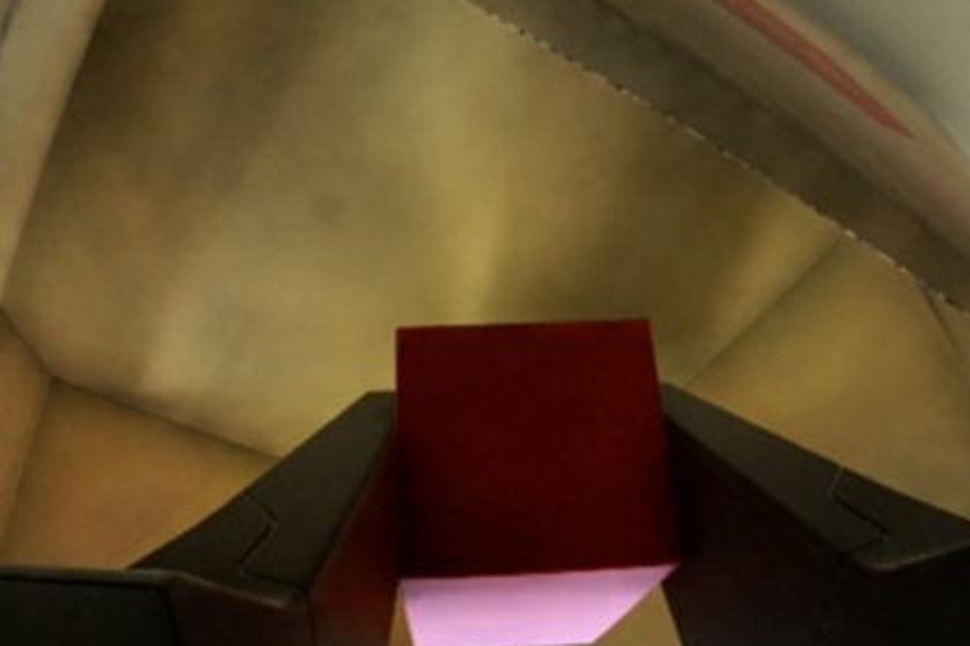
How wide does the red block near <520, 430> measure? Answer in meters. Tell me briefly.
Edge to edge, the red block near <520, 430> spans 0.029 meters.

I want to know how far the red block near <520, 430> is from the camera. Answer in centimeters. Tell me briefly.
Measured from the camera, the red block near <520, 430> is 9.4 centimeters away.

